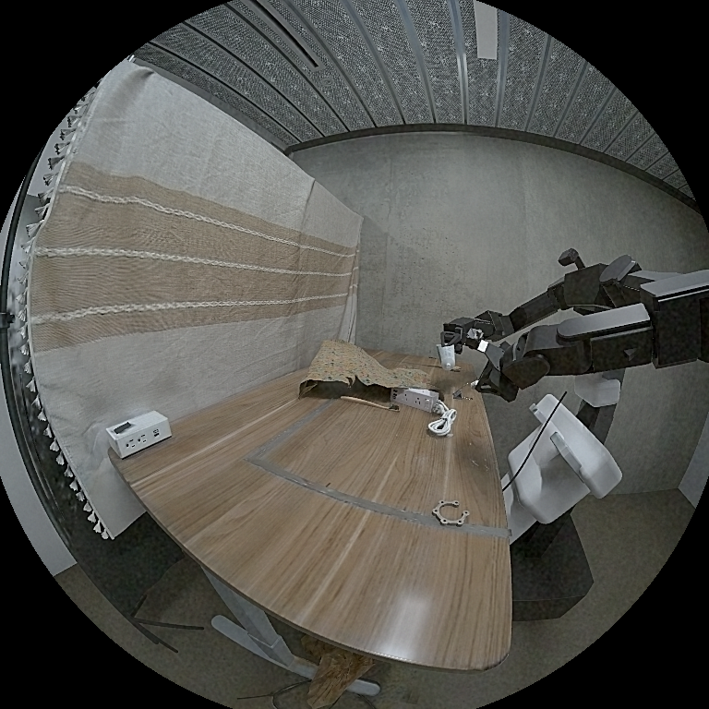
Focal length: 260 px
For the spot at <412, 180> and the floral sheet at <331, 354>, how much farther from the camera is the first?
0.400 meters.
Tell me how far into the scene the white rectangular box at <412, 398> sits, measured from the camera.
0.751 meters.
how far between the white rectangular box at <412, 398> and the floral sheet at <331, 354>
0.362 meters.
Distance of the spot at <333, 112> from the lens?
1.129 meters.
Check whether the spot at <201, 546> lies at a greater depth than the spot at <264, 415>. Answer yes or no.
No.
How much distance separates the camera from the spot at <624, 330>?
0.200 meters.
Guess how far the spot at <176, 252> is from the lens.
0.459 meters.
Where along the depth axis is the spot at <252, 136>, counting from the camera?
0.547 meters.
